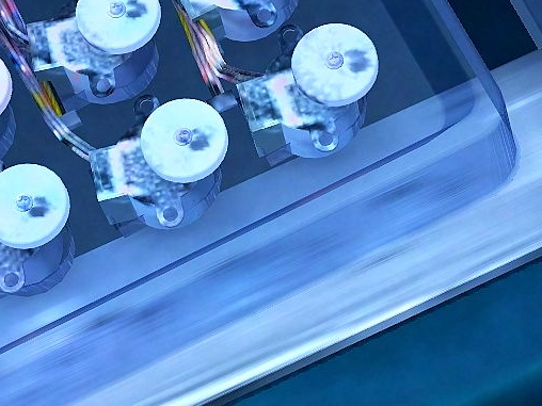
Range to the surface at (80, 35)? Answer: 54.0cm
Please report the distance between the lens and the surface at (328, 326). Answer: 52.7cm
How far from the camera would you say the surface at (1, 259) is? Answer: 51.8cm
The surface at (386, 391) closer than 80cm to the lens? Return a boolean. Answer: True
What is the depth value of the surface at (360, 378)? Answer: 52.7cm
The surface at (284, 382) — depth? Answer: 52.9cm
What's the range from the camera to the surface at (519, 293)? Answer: 53.1cm
